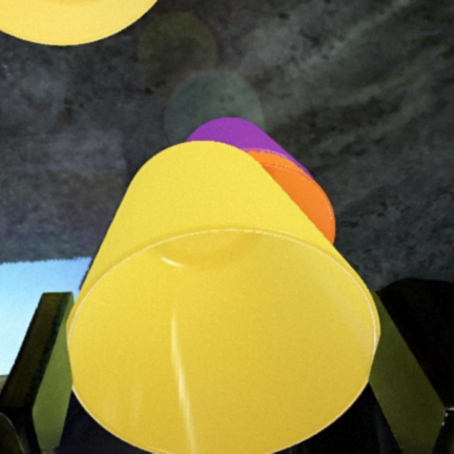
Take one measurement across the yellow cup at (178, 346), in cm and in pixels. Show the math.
True size ≈ 7.6 cm
Edges: (95, 421), (315, 224)
Size in pixels = sqrt((315 - 95)^2 + (421 - 224)^2) = 295 px
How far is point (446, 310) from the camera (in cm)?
36.3
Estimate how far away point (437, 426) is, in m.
0.09
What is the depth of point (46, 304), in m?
0.11
